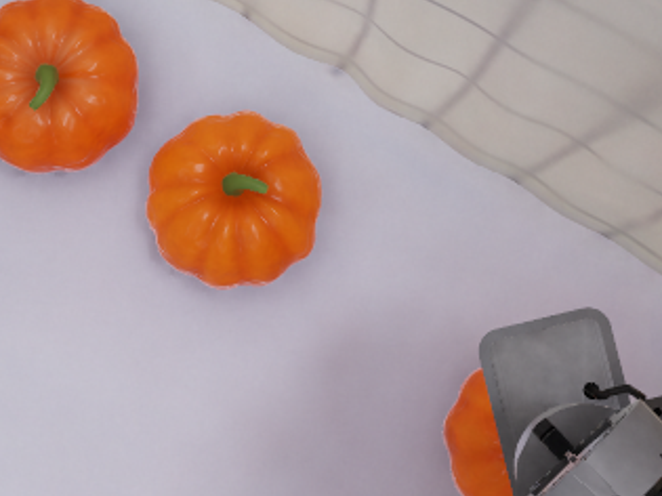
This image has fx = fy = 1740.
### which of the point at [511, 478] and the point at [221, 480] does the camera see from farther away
the point at [221, 480]

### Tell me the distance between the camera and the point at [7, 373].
~831 millimeters

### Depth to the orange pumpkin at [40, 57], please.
~804 millimeters

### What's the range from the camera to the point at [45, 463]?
~827 millimeters

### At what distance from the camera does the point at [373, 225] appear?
~853 millimeters

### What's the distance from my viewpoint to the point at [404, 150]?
~859 millimeters

